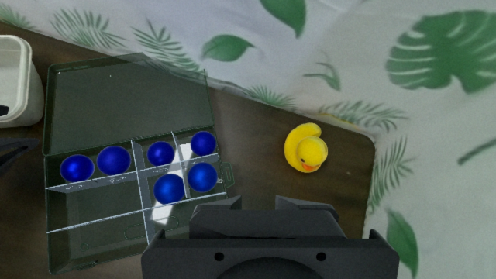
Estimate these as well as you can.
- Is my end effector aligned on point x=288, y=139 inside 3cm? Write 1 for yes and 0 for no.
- 0
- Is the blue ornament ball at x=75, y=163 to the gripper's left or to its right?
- Left.
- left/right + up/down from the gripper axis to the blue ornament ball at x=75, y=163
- Left 31cm, then down 3cm.
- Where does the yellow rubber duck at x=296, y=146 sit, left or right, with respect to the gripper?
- Right.
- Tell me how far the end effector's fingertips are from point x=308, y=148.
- 25cm.
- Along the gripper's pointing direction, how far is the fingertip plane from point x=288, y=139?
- 28cm.
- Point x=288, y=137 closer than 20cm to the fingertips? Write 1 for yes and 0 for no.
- 0
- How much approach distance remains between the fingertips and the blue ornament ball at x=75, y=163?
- 21cm.
